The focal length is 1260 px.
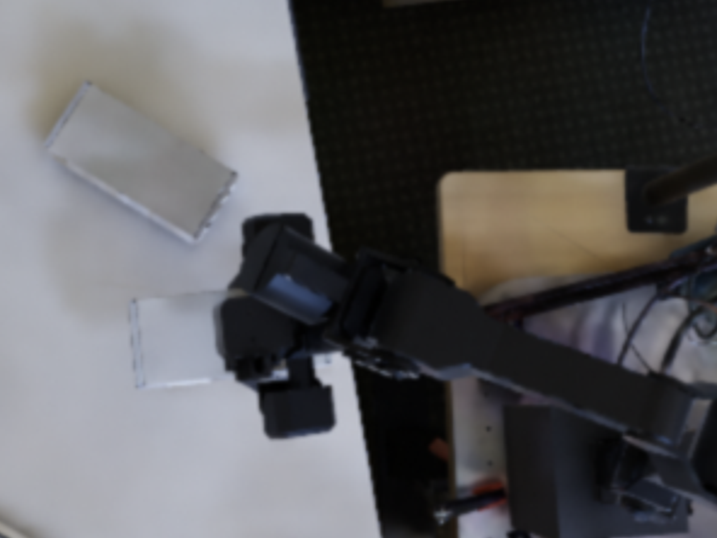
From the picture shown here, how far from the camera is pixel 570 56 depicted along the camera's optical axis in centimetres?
233.6

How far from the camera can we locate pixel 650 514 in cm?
117.4

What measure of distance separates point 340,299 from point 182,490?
0.388 meters

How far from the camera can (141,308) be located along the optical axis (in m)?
1.087

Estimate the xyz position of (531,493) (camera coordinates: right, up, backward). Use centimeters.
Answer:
(18.8, -24.4, -137.3)

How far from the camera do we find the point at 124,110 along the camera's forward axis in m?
1.203

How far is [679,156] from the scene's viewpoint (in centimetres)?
235.2

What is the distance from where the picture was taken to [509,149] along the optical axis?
2296 mm

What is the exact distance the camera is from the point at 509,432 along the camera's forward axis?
1444 mm

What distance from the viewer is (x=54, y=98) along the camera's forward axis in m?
1.245

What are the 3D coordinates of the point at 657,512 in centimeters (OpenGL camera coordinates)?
(27.7, -22.5, -117.0)

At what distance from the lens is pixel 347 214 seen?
223.1cm

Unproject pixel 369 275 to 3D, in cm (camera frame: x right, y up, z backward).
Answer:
(0.8, -0.4, -93.0)
